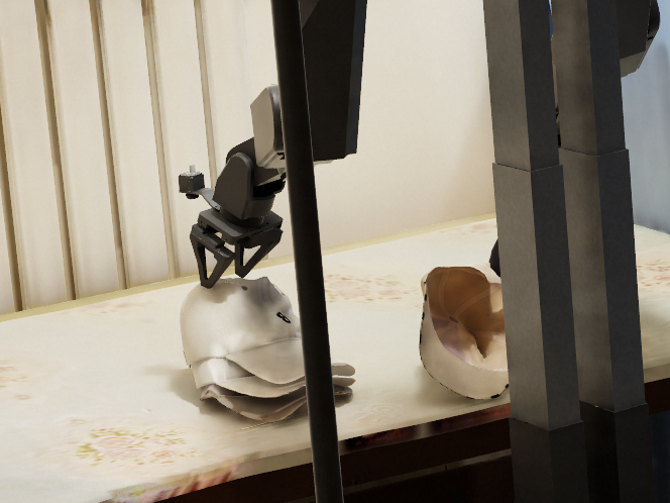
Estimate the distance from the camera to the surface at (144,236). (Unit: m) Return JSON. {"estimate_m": 5.06}
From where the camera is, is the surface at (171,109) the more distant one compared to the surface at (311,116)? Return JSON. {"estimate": true}
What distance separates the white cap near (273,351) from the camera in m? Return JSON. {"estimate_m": 4.29}
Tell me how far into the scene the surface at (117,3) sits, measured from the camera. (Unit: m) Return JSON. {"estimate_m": 4.97}
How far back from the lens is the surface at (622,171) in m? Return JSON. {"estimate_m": 3.86}
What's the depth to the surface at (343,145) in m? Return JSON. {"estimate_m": 3.98}
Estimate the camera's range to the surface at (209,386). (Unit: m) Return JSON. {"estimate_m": 4.32}
